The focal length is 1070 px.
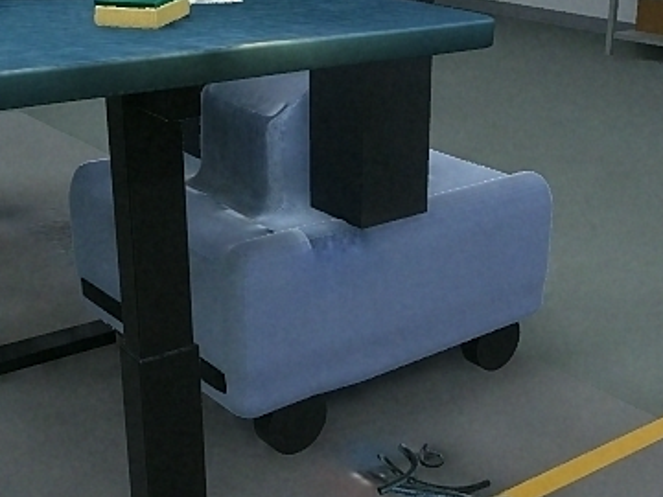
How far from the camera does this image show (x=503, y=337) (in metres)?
2.07

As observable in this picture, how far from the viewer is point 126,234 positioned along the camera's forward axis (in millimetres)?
1230

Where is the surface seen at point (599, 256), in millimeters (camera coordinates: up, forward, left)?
(-21, 2645, -672)

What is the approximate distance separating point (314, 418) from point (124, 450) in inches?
12.78

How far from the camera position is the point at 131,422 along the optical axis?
132.8 cm

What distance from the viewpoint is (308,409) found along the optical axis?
1798 mm

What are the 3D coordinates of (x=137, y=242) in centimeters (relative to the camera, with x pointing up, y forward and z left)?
(0.7, 122.1, 21.9)

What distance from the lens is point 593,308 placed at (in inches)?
92.70

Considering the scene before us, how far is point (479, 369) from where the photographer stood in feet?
6.85

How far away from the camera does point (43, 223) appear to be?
2.88 m

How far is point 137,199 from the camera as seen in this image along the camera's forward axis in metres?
1.21

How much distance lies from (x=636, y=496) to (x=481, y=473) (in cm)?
24.9

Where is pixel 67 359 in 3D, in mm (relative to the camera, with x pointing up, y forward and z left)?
(-220, 2141, 521)

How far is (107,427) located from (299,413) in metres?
0.36

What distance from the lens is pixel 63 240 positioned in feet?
9.07
